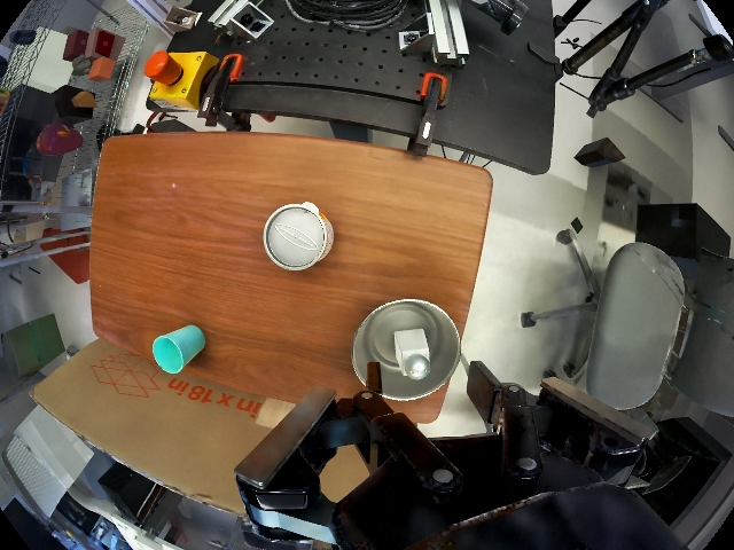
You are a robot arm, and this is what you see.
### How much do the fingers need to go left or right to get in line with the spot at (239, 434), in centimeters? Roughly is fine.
About 20 cm to the left, I think.

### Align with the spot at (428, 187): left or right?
Confirmed: right.

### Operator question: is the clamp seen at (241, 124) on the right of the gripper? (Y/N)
N

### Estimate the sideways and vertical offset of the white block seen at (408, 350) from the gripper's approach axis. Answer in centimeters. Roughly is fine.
Move 1 cm to the right and 3 cm down.

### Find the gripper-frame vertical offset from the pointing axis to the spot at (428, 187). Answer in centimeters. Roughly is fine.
The up/down offset of the spot at (428, 187) from the tool axis, in the gripper's frame, is 14 cm up.

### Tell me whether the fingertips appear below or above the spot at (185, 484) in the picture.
The fingertips appear above the spot at (185, 484) in the picture.

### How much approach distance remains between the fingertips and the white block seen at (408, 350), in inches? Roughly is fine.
Something like 5 in.

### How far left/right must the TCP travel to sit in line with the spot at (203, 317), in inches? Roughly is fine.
My estimate is 10 in to the left.

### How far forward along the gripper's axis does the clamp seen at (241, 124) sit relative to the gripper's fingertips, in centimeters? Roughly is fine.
Something like 23 cm.

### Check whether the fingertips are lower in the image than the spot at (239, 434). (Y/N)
N.

